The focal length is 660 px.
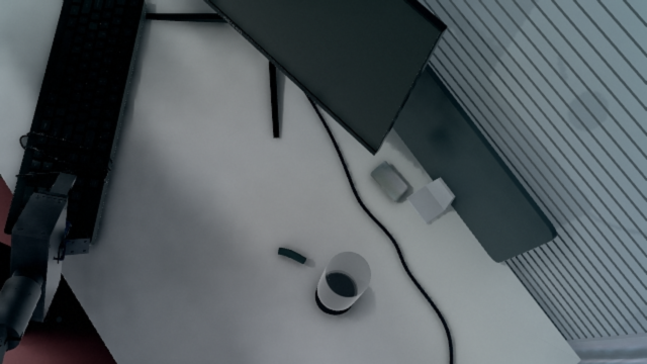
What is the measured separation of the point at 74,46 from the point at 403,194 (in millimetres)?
615

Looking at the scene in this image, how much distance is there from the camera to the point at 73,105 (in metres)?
1.09

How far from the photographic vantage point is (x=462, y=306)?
1.07 metres

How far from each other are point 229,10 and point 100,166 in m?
0.32

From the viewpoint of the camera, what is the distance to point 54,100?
1.09m

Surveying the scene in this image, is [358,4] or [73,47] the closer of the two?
[358,4]

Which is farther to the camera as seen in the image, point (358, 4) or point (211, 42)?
point (211, 42)

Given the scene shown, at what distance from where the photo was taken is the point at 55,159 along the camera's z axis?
1.06 metres

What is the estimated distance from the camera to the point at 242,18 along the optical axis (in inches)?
40.12

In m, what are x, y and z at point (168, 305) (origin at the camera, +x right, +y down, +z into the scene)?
(-0.244, 0.195, 1.036)

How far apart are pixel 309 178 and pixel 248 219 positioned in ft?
0.41

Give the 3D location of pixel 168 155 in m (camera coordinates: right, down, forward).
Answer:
(-0.260, -0.045, 1.102)

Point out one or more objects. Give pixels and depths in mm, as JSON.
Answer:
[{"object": "black computer monitor", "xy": [321, 52], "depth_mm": 908}, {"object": "grey rounded slab", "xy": [380, 176], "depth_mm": 1109}]

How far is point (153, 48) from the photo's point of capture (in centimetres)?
115.2

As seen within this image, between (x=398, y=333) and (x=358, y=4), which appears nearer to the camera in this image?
(x=358, y=4)

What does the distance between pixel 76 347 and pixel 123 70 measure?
65.0 cm

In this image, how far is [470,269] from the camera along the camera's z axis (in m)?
1.09

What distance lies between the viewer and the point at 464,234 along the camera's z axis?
1.11m
